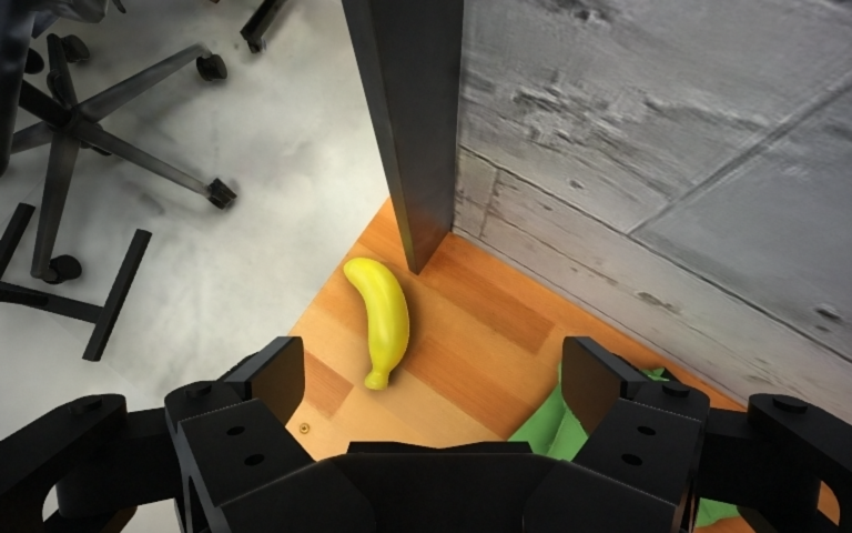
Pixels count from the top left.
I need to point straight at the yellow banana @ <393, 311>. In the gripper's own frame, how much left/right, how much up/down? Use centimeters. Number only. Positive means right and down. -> (-2.5, 1.6)
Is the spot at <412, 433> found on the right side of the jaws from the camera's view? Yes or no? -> no
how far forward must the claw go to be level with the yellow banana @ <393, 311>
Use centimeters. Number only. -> 12.6
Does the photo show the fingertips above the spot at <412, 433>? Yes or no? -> yes
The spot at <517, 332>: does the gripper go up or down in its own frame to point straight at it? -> down
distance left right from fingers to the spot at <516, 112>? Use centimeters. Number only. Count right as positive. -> 3.2
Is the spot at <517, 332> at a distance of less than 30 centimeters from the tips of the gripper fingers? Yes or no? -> yes
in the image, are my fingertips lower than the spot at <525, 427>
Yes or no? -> no
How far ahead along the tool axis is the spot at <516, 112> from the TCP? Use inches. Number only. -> 1.0
